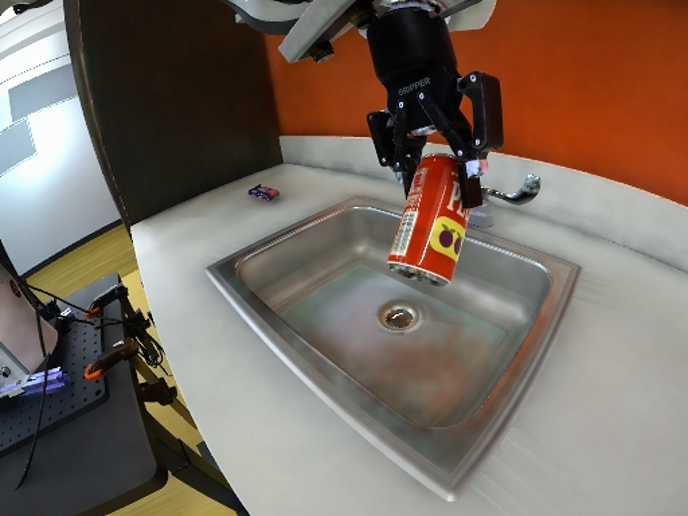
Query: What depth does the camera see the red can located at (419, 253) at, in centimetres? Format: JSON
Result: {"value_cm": 21.9}
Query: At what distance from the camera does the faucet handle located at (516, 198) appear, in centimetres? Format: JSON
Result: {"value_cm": 40.4}
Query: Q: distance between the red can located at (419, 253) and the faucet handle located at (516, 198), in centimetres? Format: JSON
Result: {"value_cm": 29.3}
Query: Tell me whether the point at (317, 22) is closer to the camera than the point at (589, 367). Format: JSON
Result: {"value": true}
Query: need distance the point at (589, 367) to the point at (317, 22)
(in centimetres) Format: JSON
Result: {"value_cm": 38.3}
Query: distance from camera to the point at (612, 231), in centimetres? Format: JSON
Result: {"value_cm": 37.0}
